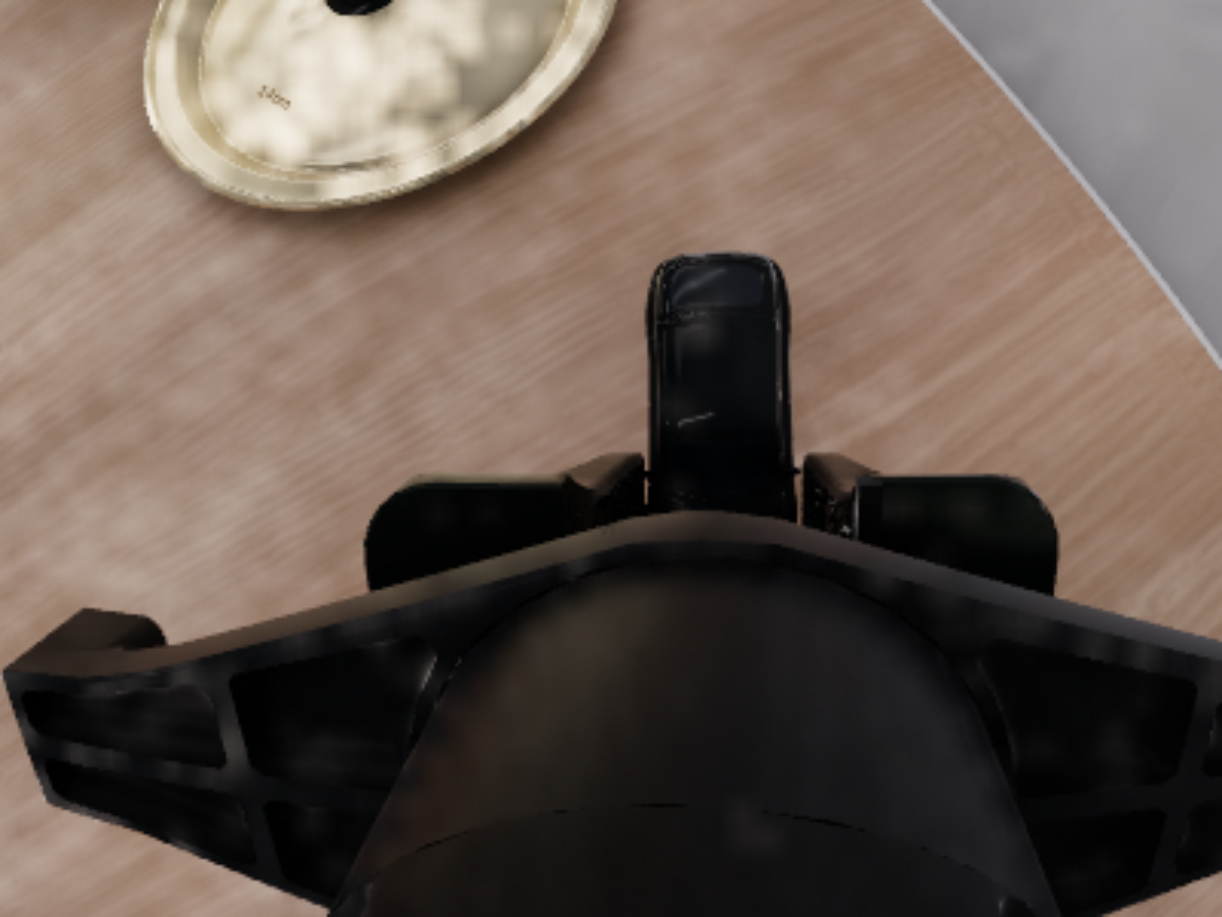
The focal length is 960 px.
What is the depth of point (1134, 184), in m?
0.251
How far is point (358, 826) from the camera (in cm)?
9.4
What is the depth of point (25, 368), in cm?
23.8
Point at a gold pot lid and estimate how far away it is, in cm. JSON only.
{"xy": [285, 35], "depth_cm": 26.3}
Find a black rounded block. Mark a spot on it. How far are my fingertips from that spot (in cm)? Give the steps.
Where the fingertips would meet: at (723, 511), depth ≈ 17.7 cm
Black rounded block: at (704, 456), depth ≈ 16.6 cm
Ahead = object depth − fingertip depth = 16.6 − 17.7 = -1.1 cm
Right of the fingertips ≈ -0.3 cm
Down from the fingertips ≈ -1.1 cm
Total distance = √(ahead² + right² + down²) = √((-1.1)² + (-0.3)² + (-1.1)²) = 1.6 cm
